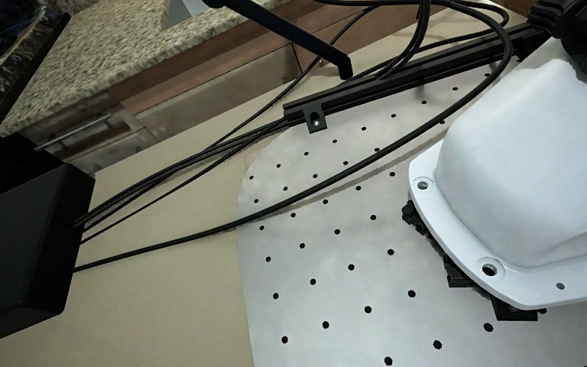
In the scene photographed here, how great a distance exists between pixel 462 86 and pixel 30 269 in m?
0.586

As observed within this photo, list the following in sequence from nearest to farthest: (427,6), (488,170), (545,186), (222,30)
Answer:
(545,186), (488,170), (427,6), (222,30)

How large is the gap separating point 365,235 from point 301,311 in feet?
0.316

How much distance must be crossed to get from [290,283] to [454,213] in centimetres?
16.3

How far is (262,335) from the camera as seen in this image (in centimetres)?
26.8

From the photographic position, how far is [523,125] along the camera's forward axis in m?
0.166

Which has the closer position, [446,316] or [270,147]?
[446,316]

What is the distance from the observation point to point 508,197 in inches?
6.62

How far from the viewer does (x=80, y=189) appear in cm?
48.0

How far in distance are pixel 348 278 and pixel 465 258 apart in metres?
0.104

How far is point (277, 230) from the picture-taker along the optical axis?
32.6 centimetres

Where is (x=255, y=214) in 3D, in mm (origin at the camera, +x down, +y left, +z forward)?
(36, 43, 329)

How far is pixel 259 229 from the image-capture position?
0.334m

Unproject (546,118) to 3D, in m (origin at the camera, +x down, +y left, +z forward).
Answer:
(-0.036, -0.139, 0.158)

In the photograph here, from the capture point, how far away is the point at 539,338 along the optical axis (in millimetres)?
205

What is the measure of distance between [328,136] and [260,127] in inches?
4.36

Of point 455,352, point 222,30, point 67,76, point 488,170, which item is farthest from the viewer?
point 67,76

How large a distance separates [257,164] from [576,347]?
1.128 feet

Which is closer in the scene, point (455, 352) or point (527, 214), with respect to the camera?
point (527, 214)

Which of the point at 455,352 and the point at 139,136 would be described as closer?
the point at 455,352

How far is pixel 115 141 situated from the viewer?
71.6 cm

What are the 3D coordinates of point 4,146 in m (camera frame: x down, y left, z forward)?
(-0.080, 0.620, 0.616)

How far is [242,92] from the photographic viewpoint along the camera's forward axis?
68.0 cm
